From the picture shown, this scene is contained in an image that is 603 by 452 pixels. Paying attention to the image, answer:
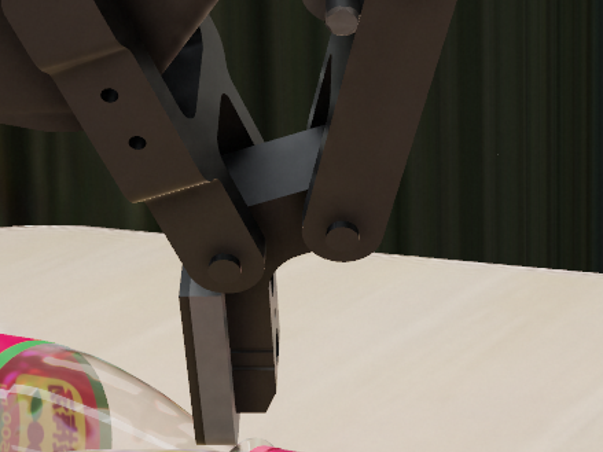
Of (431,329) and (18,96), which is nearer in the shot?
(18,96)

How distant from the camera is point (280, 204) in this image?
29.8 centimetres

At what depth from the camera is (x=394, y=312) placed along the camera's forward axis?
2.560 feet

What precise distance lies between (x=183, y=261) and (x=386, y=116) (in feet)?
0.136

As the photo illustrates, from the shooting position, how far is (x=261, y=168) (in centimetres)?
30.4

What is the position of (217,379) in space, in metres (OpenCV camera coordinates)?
(-0.013, 0.025, 0.319)

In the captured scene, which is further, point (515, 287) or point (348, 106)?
point (515, 287)

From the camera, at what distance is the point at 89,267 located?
2.852ft

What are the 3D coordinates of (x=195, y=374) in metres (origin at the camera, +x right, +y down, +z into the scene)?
(-0.017, 0.024, 0.318)

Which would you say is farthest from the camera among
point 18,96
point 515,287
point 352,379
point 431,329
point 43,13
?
point 515,287

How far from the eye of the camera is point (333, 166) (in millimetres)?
287

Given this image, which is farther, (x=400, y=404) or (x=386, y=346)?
(x=386, y=346)

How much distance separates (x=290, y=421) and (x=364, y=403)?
30 millimetres

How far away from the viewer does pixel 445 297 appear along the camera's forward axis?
2.627 ft

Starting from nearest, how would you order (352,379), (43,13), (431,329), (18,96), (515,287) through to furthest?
1. (43,13)
2. (18,96)
3. (352,379)
4. (431,329)
5. (515,287)

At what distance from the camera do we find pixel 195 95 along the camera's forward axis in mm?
290

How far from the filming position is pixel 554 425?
639 millimetres

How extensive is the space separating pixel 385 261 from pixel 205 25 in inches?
22.28

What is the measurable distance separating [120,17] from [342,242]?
51 mm

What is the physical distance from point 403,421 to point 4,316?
0.688 feet

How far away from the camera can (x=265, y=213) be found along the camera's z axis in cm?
30.0

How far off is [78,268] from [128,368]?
0.160 m

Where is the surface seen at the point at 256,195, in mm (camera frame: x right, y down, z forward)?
(-7, -5, 300)
